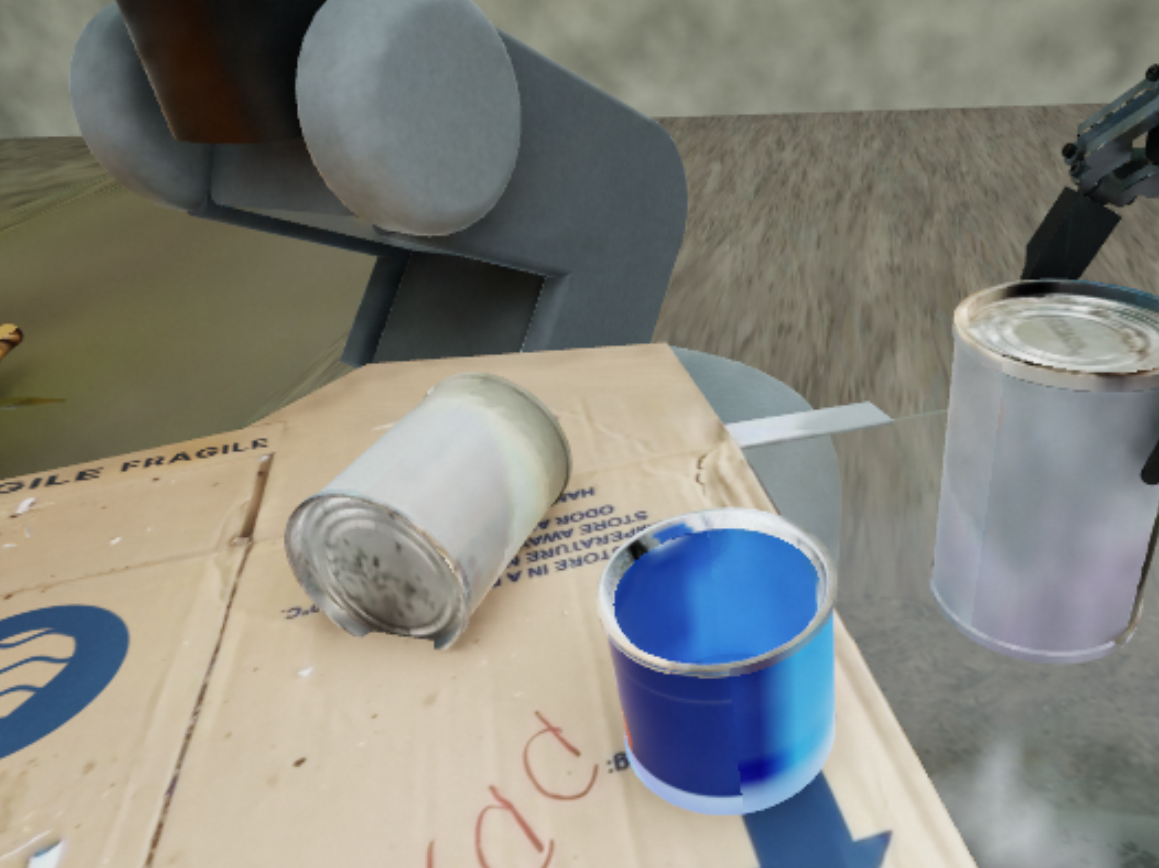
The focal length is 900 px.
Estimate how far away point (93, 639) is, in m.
0.363
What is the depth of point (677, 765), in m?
0.257
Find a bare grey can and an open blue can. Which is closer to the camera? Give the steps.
Bare grey can: at (391, 525), depth ≈ 31.7 cm
Open blue can: at (737, 684), depth ≈ 23.6 cm
Compare the depths: 23.6 < 31.7
Closer to the camera: open blue can
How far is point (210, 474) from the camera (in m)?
0.468
